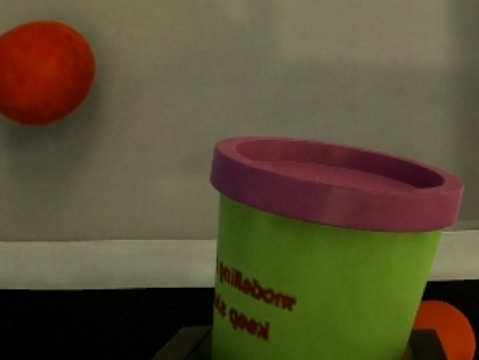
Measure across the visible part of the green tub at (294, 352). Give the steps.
Physical size ≈ 3.8 cm
Opposite edges: (213, 318), (404, 349)
Apparent size = √((404 − 213)² + (349 − 318)²) = 193 px
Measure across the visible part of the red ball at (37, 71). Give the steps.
Physical size ≈ 4.2 cm
Opposite edges: (0, 34), (76, 109)
Apparent size = √((76 − 0)² + (109 − 34)²) = 107 px
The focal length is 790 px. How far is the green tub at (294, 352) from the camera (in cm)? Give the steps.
Depth = focal length × physical size / apparent size = 790 × 3.8 / 193 = 15.6 cm
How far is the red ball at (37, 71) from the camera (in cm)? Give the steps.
Depth = focal length × physical size / apparent size = 790 × 4.2 / 107 = 31.0 cm
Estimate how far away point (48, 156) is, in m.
0.355
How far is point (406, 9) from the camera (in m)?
0.366
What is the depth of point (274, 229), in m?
0.140
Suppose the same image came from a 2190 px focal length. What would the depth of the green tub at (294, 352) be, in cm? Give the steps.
Depth = focal length × physical size / apparent size = 2190 × 3.8 / 193 = 43.1 cm
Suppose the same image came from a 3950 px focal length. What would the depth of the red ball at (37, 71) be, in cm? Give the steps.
Depth = focal length × physical size / apparent size = 3950 × 4.2 / 107 = 155.0 cm
